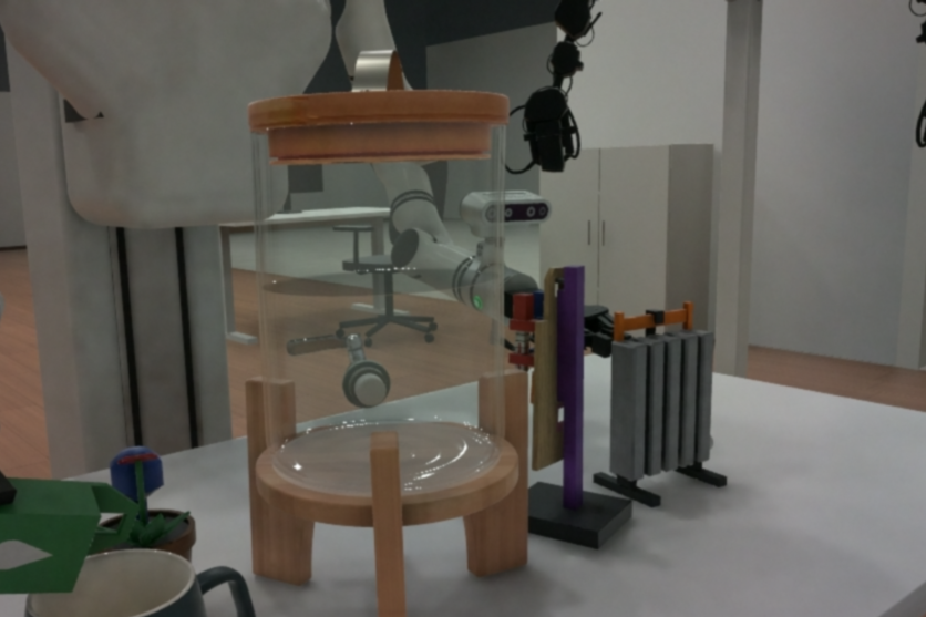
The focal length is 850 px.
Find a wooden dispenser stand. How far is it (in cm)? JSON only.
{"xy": [495, 528], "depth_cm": 58.7}
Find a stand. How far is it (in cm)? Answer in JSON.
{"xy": [580, 523], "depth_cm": 63.7}
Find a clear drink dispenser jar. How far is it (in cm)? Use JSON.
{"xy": [402, 239], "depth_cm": 44.4}
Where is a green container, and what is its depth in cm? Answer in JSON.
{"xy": [13, 559], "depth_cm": 37.1}
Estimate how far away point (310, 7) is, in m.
0.953
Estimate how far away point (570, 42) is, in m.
1.709
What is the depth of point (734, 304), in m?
1.743
